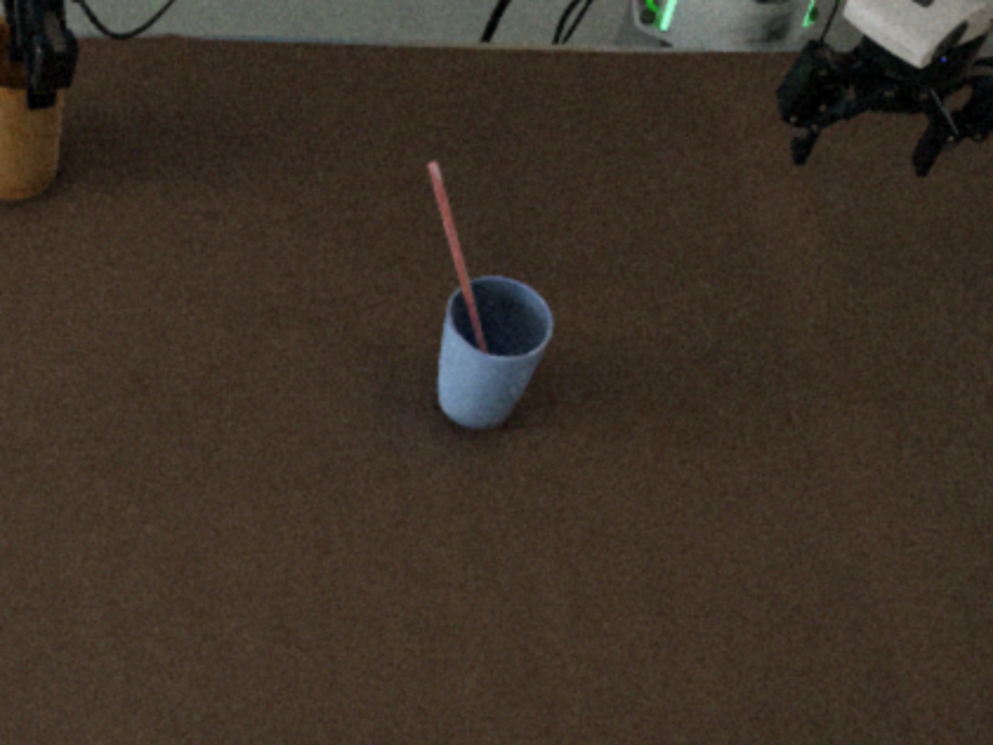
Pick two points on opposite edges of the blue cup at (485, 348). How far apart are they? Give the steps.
True span ~ 12.0 cm
Edges: (453, 421), (516, 280)
Span in pixels = sqrt((516 - 453)**2 + (421 - 280)**2) = 154 px
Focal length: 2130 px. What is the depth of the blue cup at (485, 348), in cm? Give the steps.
Depth = focal length * true span / span in pixels = 2130 * 12.0 / 154 = 166.0 cm
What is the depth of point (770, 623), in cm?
155.8
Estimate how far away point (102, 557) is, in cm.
152.1
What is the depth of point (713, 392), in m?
1.685
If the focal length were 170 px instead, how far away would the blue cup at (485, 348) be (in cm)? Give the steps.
Depth = focal length * true span / span in pixels = 170 * 12.0 / 154 = 13.2 cm
